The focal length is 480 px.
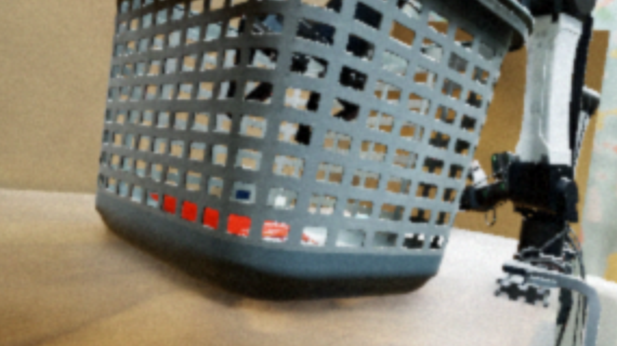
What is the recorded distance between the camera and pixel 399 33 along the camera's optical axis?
73.63 inches

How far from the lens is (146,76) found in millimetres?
497

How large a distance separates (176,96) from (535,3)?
1.497 ft

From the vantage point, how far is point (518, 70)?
1614 mm

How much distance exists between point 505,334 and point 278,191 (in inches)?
16.88

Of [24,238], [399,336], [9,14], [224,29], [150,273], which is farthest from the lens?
[9,14]

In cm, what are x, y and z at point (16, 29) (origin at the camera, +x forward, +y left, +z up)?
(84.4, 39.3, 20.9)

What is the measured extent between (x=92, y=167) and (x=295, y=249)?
0.73m

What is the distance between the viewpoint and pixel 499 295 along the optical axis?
0.51 m

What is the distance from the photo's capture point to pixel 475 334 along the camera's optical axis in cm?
34.9

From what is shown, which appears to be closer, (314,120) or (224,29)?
(314,120)

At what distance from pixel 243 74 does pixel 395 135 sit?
116mm

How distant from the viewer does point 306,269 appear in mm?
354

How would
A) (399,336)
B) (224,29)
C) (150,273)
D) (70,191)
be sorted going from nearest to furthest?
(399,336)
(224,29)
(150,273)
(70,191)

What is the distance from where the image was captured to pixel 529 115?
0.59m

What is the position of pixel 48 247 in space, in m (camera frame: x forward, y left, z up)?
(0.487, 0.202, -0.062)

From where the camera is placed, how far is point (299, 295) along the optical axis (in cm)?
37.0

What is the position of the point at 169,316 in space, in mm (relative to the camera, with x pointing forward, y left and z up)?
(325, 74, -85)

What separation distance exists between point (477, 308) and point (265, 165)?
0.813 ft

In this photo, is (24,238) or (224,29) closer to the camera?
(224,29)

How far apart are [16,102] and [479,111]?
0.72m

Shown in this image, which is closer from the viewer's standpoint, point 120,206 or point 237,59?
point 237,59

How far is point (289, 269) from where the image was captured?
350mm
